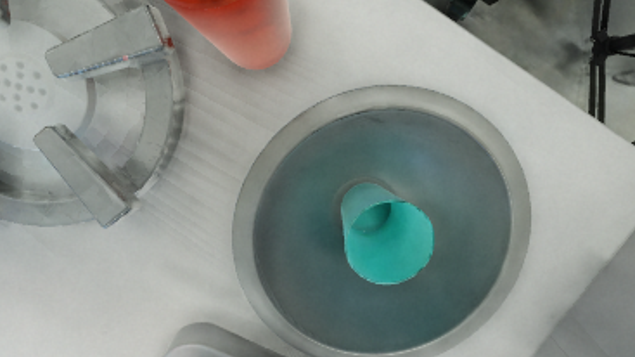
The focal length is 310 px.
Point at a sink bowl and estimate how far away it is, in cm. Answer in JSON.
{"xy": [490, 210], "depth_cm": 18.7}
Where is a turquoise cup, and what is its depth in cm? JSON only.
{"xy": [388, 250], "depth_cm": 20.3}
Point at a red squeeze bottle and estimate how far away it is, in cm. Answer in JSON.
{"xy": [260, 30], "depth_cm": 9.7}
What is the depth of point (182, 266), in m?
0.173
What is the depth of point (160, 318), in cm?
17.9
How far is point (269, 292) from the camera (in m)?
0.179
